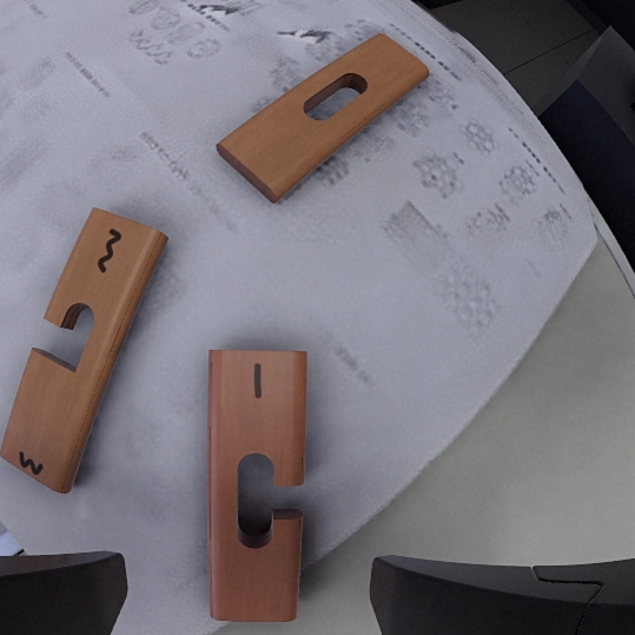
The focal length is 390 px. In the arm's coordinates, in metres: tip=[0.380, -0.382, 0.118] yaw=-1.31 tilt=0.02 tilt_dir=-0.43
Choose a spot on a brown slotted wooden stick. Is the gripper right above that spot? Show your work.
Brown slotted wooden stick: pixel (239, 589)
Spot straight below the gripper: (250, 502)
Gap right in the picture ≈ -0.003 m
Gap up in the picture ≈ -0.027 m
Picture right, in the arm's axes = (cos(yaw), sin(yaw)) = (cos(-1.31), sin(-1.31)) = (0.258, -0.966)
Picture up, in the arm's axes = (-sin(yaw), cos(yaw)) = (0.966, 0.258)
Move = gap right × picture right + gap up × picture up = -0.003 × (0.258, -0.966) + (-0.027) × (0.966, 0.258) = (-0.027, -0.004) m
Target = tip + move = (0.380, -0.382) + (-0.027, -0.004) = (0.353, -0.386) m
Length of the move = √((-0.027)² + (-0.004)²) = 0.027 m
Lined up (within 0.02 m)? 0.027 ≥ 0.02, so no
